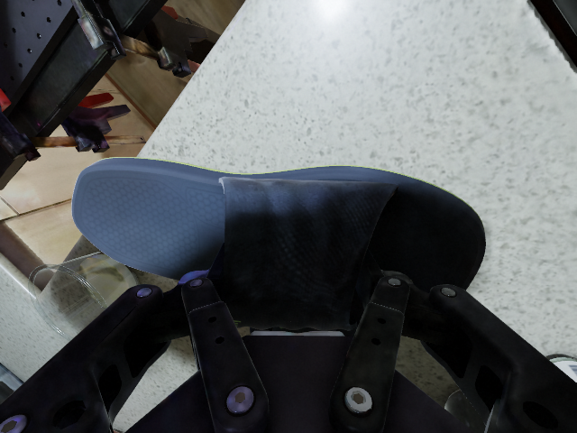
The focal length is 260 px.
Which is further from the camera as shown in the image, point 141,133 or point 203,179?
point 141,133

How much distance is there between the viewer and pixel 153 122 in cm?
126.9

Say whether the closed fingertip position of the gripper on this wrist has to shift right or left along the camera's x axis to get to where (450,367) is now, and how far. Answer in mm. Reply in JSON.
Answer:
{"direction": "right", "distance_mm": 55}

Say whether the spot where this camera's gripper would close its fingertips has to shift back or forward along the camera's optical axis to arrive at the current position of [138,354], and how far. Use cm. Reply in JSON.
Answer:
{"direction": "back", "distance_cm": 5.7}

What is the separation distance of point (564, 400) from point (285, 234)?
0.094 meters

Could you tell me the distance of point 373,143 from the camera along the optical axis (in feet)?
0.845

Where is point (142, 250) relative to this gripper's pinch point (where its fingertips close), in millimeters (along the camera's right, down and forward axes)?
(-116, 6, 47)

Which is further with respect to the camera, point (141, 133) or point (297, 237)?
point (141, 133)

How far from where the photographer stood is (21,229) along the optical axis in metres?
0.578

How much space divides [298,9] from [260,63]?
2.18 inches

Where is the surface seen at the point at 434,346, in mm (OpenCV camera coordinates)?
(57, 51, 104)

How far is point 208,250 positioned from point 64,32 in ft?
1.063

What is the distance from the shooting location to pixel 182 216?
18.6cm

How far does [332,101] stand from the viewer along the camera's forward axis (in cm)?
25.3

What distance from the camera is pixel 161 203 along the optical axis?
186 millimetres

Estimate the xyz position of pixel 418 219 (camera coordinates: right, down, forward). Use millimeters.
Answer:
(69, 2, 140)

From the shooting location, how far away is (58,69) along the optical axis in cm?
32.2

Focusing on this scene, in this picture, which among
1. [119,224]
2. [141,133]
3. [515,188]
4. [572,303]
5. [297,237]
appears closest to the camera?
[297,237]

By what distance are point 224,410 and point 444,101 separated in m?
0.271

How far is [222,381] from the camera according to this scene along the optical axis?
2.41 inches

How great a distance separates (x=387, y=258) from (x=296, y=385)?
107 millimetres

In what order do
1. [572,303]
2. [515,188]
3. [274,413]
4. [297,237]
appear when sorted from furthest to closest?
[572,303] → [515,188] → [297,237] → [274,413]

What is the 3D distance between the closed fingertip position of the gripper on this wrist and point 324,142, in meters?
0.150

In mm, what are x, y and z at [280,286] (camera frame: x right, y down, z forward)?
(-4, 33, 125)

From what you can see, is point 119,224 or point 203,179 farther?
point 119,224

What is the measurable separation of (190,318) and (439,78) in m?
0.262

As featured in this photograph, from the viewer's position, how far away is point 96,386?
6.6 cm
